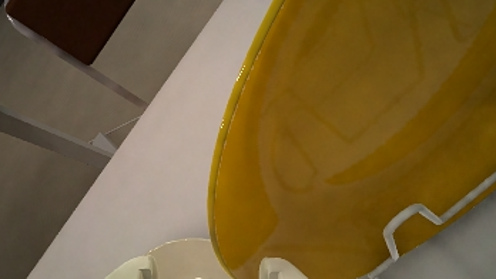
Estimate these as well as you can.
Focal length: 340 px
The distance between the lens and the spot at pixel (445, 232) is 20.5 cm.
The distance from the fingertips to the spot at pixel (290, 34) is 6.8 cm.
The sideways correction needed to align the end effector with the spot at pixel (445, 232) is 13.7 cm to the right.
